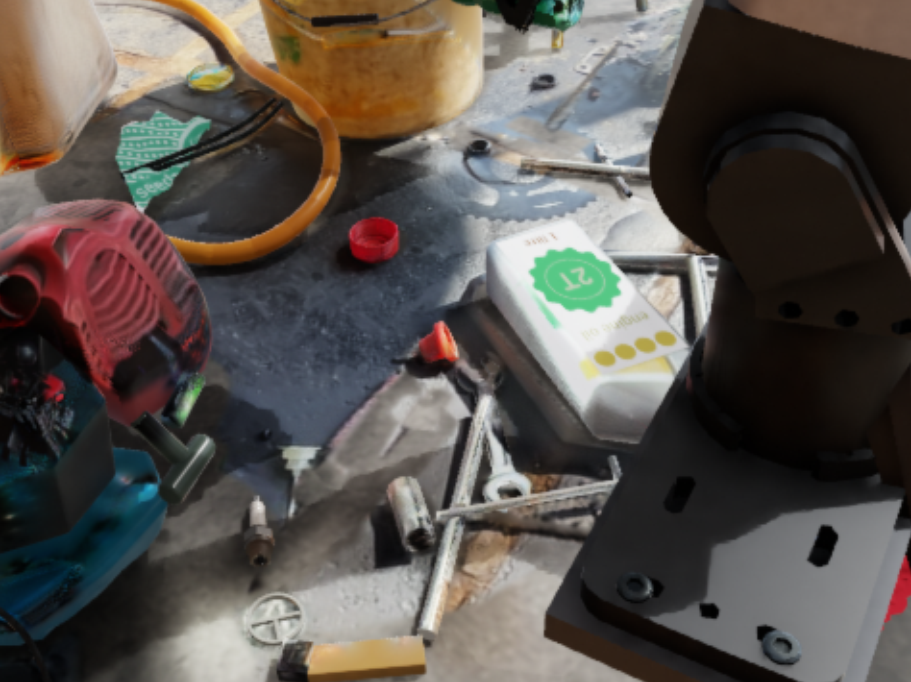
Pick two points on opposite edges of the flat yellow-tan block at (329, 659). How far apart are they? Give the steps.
Physical span ≈ 8.6 cm
Edges: (278, 661), (424, 658)
Apparent span = √((424 - 278)² + (661 - 658)²) = 146 px
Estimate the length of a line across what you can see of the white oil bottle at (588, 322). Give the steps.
Physical span ≈ 8.8 cm
Edges: (540, 364), (633, 284)
Apparent span = √((633 - 540)² + (364 - 284)²) = 123 px
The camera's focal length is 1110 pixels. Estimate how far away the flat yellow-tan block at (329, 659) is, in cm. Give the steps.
Depth = focal length × physical span / apparent span = 1110 × 8.6 / 146 = 65.4 cm
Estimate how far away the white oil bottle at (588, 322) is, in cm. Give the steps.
Depth = focal length × physical span / apparent span = 1110 × 8.8 / 123 = 79.4 cm
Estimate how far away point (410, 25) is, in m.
1.017
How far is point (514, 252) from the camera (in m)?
0.854
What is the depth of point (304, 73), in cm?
107.8
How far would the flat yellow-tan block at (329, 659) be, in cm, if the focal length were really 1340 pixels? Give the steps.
Depth = focal length × physical span / apparent span = 1340 × 8.6 / 146 = 78.9 cm
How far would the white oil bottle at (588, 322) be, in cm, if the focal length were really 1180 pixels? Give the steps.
Depth = focal length × physical span / apparent span = 1180 × 8.8 / 123 = 84.4 cm
